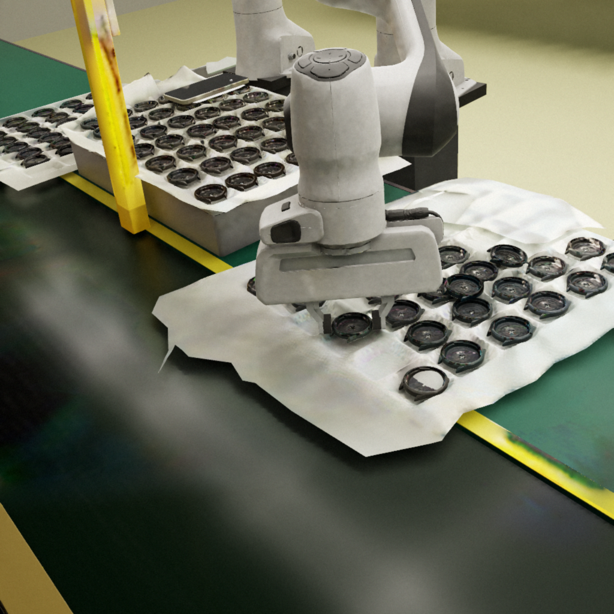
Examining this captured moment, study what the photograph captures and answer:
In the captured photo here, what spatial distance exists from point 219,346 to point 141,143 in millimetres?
495

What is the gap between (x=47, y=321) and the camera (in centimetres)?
97.7

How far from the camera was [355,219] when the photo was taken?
2.450 feet

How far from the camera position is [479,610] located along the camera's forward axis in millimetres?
574

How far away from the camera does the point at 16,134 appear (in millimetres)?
1573

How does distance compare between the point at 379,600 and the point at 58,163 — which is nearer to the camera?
the point at 379,600

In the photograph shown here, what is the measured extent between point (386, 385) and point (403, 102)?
291mm

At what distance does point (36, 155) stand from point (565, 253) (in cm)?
99.9

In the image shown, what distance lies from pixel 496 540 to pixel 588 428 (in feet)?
0.527

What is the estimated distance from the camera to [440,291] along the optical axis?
0.921 meters

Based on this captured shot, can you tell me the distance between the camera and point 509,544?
0.621 m

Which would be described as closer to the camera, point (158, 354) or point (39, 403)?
point (39, 403)

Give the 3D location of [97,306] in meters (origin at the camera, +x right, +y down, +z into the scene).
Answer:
(-0.276, 0.000, 0.996)

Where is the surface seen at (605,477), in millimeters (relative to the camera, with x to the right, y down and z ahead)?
(261, 149, 662)

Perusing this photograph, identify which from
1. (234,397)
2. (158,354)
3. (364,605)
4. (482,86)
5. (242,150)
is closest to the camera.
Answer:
(364,605)

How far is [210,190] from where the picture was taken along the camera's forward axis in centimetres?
107.2

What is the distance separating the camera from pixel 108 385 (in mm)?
852
